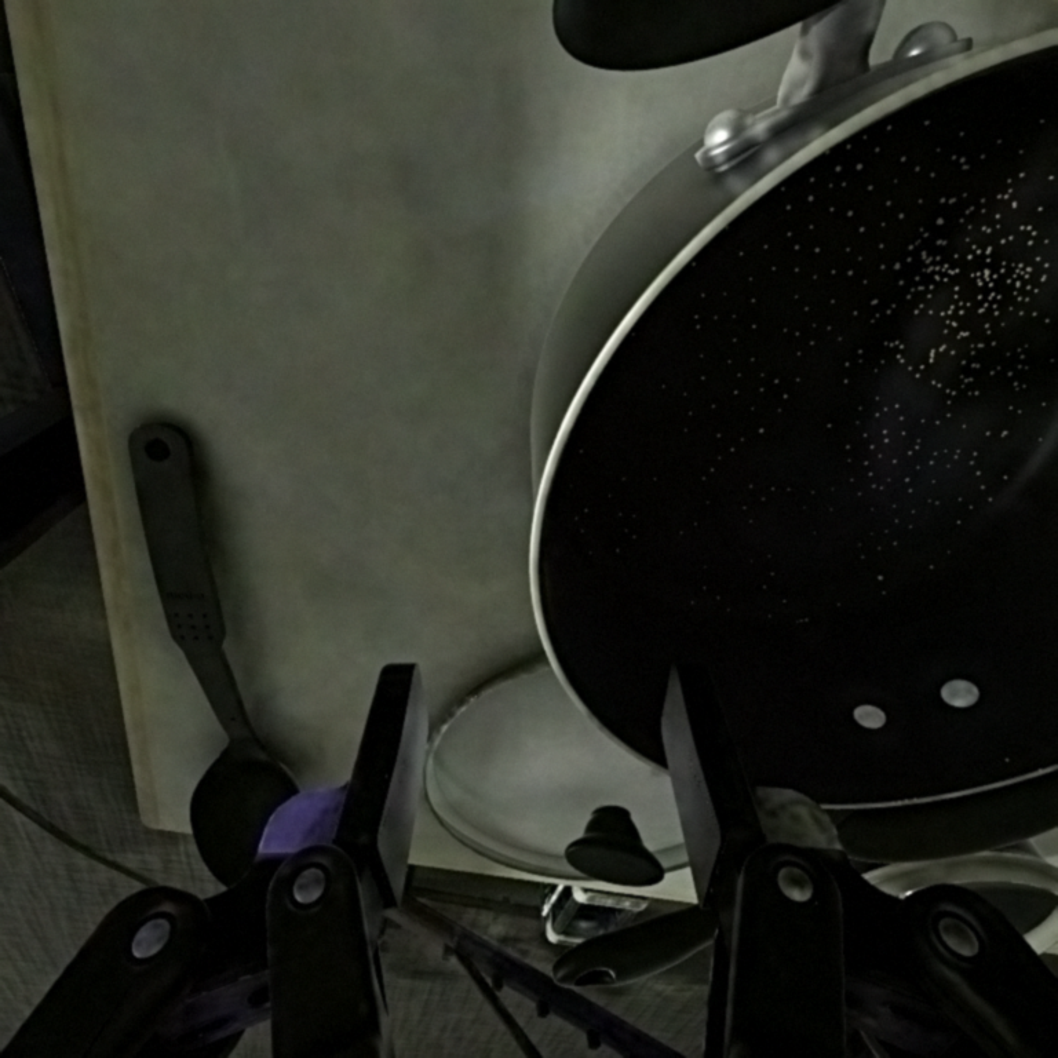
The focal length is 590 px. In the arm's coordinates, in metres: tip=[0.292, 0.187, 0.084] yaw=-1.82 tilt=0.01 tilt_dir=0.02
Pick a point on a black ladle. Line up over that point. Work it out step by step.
Black ladle: at (181, 555)
Going straight down, the gripper lands at: (541, 562)
Gap right in the picture ≈ -0.161 m
Gap up in the picture ≈ -0.063 m
Picture right, in the arm's axes = (cos(yaw), sin(yaw)) = (cos(-1.82), sin(-1.82)) = (-0.247, -0.969)
Picture up, in the arm's axes = (-sin(yaw), cos(yaw)) = (0.969, -0.247)
Move = gap right × picture right + gap up × picture up = -0.161 × (-0.247, -0.969) + (-0.063) × (0.969, -0.247) = (-0.021, 0.172) m
Target = tip + move = (0.292, 0.187) + (-0.021, 0.172) = (0.271, 0.359) m
Length of the move = √((-0.021)² + 0.172²) = 0.173 m
Lined up to begin with (within 0.02 m)? 0.173 ≥ 0.02, so no
